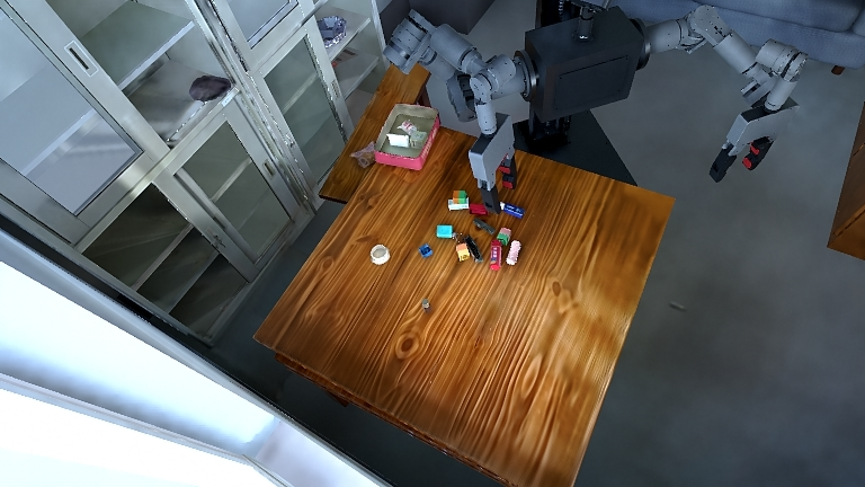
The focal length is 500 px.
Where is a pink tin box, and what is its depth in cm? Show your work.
Position in the image: (420, 121)
Edges: (382, 125), (431, 145)
Size in the image = √((431 - 382)² + (145 - 125)²) = 53 px
Real size ≈ 20.1 cm
Distance from the camera = focal length · real size / size in the image = 500 · 20.1 / 53 = 189.6 cm
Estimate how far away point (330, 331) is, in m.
1.529
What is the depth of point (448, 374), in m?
1.420
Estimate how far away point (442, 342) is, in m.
1.471
